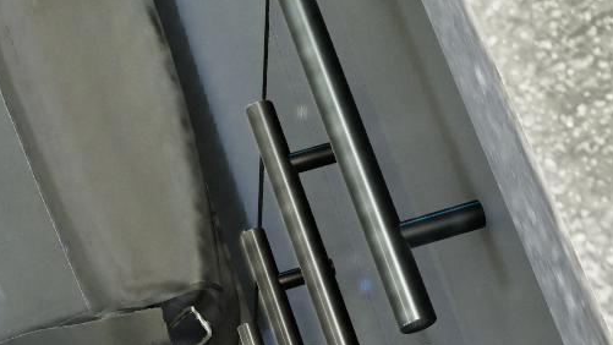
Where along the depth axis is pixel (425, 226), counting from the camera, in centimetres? 49.1 centimeters.
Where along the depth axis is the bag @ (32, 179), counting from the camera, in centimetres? 109.8 centimeters.
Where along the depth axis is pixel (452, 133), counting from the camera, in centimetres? 50.6 centimeters.
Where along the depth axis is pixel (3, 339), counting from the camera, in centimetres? 116.7 centimeters.
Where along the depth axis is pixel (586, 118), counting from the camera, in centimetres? 39.5 centimeters.
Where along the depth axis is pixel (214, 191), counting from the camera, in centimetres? 118.4 centimeters.
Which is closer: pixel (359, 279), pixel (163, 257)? Pixel (359, 279).
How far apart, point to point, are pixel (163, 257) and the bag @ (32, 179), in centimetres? 13.2 centimeters.
